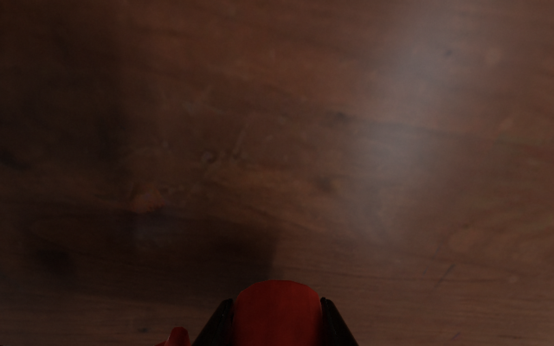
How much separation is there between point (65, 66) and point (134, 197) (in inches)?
2.27

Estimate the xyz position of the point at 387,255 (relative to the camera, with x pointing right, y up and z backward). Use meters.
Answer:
(0.058, -0.044, -0.128)

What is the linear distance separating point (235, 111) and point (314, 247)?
0.08 metres

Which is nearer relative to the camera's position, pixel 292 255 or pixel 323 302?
pixel 323 302

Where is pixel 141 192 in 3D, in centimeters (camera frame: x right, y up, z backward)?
(-6.3, -0.9, -11.2)

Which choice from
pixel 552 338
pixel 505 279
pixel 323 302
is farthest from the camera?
pixel 552 338

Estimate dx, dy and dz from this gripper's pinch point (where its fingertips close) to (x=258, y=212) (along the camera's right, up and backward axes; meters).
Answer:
(-0.009, 0.036, -0.025)

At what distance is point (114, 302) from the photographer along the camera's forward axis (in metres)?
0.14

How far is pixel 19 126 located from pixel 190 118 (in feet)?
0.23

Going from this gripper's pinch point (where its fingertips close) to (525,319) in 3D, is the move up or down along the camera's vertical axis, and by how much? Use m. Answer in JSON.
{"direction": "down", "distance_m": 0.036}

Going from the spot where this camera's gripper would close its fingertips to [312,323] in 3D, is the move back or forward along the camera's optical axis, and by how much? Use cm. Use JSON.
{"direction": "back", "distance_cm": 1.7}

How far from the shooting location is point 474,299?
14.2 cm

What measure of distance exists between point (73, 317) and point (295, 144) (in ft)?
0.56

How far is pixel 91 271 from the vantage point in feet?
0.43

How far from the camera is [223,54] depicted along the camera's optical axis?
0.291 ft

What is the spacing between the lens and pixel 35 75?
9.1 centimetres

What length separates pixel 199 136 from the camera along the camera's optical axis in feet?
0.33

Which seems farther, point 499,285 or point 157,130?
point 499,285

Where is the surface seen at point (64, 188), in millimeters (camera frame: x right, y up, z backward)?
(-97, -7, -111)

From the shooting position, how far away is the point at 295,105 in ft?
0.32

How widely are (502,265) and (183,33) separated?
190mm

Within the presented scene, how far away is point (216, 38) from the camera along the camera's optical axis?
87mm

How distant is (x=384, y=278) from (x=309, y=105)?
0.345 feet

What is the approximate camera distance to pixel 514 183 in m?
0.11

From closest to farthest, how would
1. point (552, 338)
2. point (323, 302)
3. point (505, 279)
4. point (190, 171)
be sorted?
point (323, 302) → point (190, 171) → point (505, 279) → point (552, 338)

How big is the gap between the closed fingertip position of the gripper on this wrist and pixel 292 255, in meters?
0.04

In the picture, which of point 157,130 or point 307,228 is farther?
point 307,228
